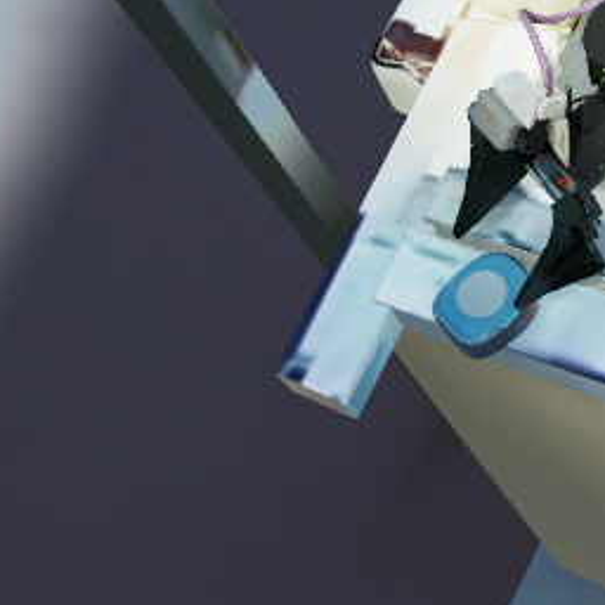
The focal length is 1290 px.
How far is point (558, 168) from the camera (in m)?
0.962
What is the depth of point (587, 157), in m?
0.981
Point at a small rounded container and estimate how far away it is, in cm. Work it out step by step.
Location: (476, 327)
Opposite edges: (461, 269), (515, 337)
Size in pixels = sqrt((515 - 461)^2 + (337 - 269)^2) = 87 px
Actual size ≈ 7.4 cm
Depth = focal length * actual size / size in pixels = 1290 * 7.4 / 87 = 109.7 cm
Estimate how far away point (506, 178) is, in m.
1.062
